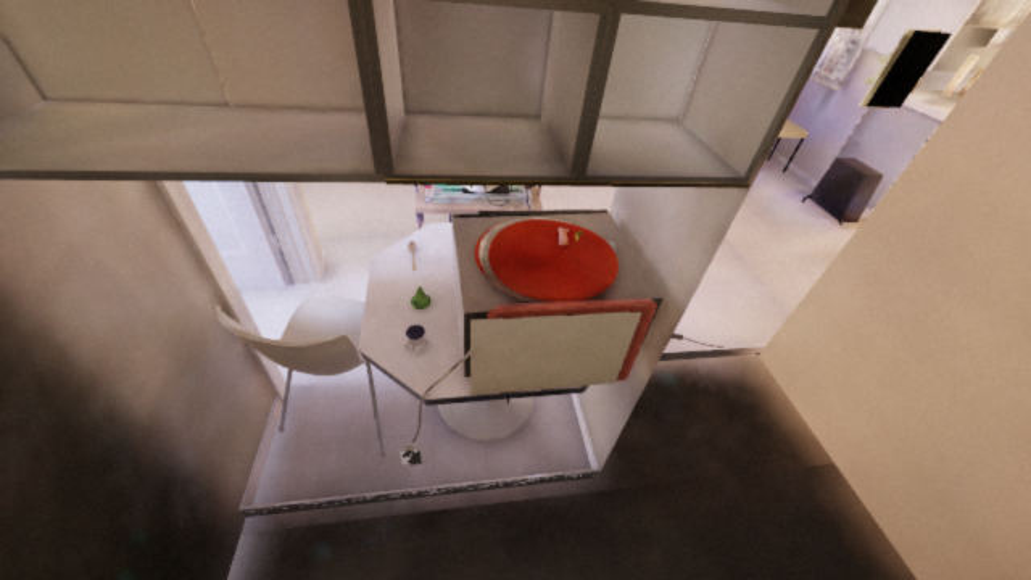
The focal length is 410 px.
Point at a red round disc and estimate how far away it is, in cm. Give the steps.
Location: (546, 276)
Edges: (488, 252), (618, 270)
Span in the image = sqrt((618 - 488)**2 + (270 - 252)**2) = 131 px
Real span ~ 37.7 cm
Depth = focal length * real span / span in the image = 410 * 37.7 / 131 = 118.0 cm
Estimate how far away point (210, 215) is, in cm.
206.0
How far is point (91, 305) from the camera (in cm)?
91.3
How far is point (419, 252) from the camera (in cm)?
166.2
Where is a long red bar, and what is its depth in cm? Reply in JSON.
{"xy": [538, 310], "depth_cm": 102.2}
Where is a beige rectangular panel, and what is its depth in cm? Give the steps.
Location: (601, 337)
Edges: (470, 357), (628, 349)
Span in the image = sqrt((628 - 470)**2 + (357 - 349)**2) = 158 px
Real span ~ 44.8 cm
Depth = focal length * real span / span in the image = 410 * 44.8 / 158 = 116.3 cm
